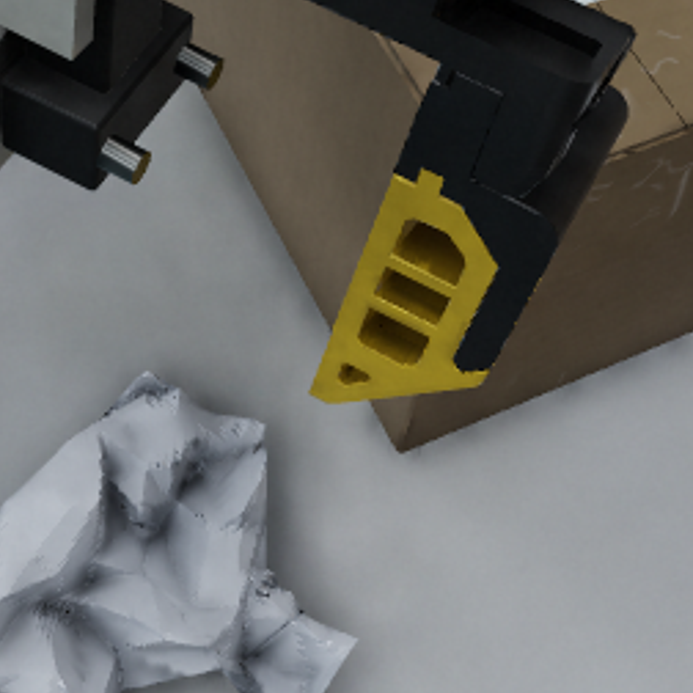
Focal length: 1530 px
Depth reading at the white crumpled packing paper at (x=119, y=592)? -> Roughly 42.2 cm.
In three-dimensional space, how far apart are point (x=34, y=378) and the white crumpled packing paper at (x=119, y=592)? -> Straight line: 8.0 cm.
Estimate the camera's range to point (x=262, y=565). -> The depth is 42.8 cm.
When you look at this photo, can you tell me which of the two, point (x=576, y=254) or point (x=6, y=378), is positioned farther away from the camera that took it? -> Point (x=6, y=378).
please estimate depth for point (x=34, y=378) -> The camera is 46.6 cm from point (x=34, y=378).
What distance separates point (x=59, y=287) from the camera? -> It's about 48.2 cm away.
